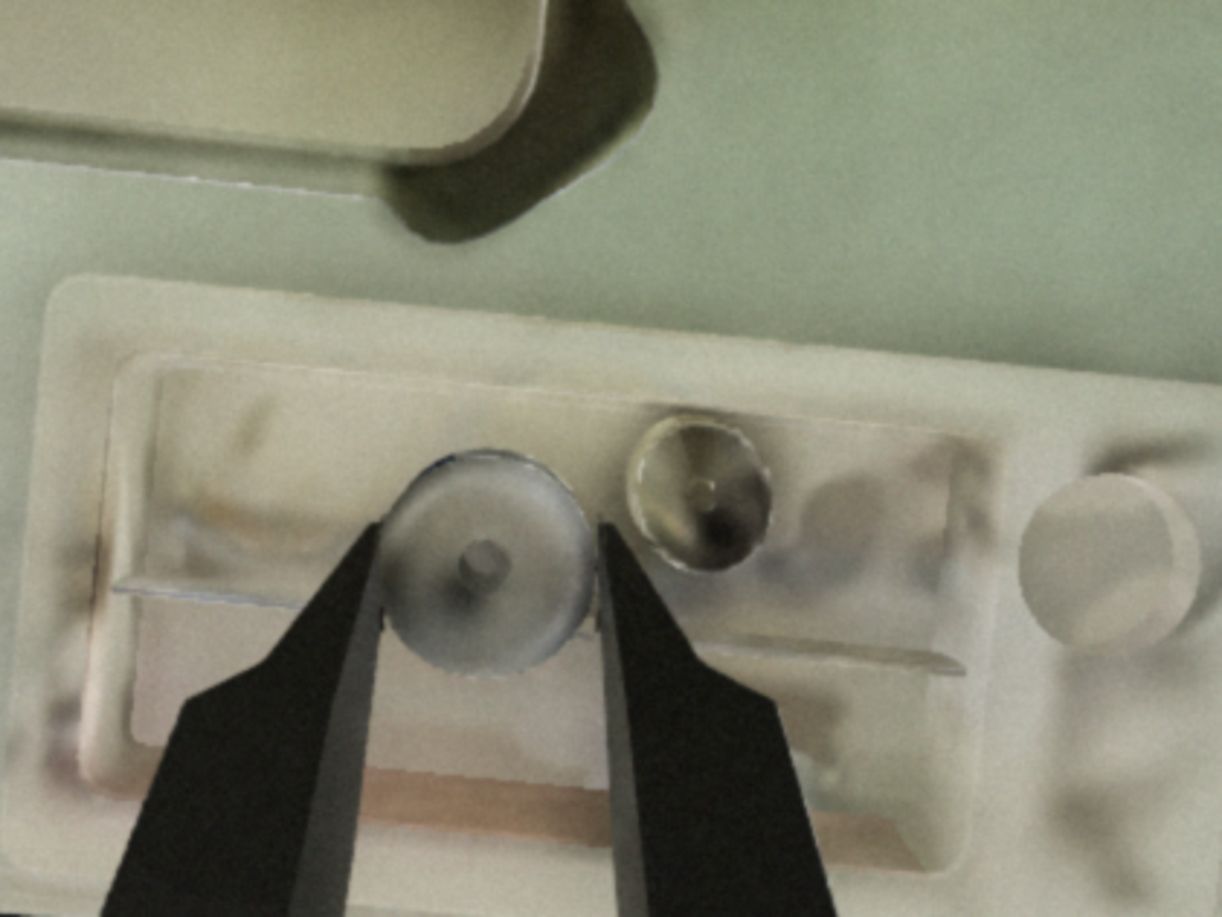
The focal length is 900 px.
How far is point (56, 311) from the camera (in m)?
0.134
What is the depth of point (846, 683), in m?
0.146
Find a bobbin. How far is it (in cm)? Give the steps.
Pixel: (457, 602)
Edge pixels: (489, 446), (489, 678)
Span in the image = 678 - 446 = 232 px
True span ≈ 2.7 cm
Distance = focal length · true span / span in the image = 900 · 2.7 / 232 = 10.5 cm
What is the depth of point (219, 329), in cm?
13.4
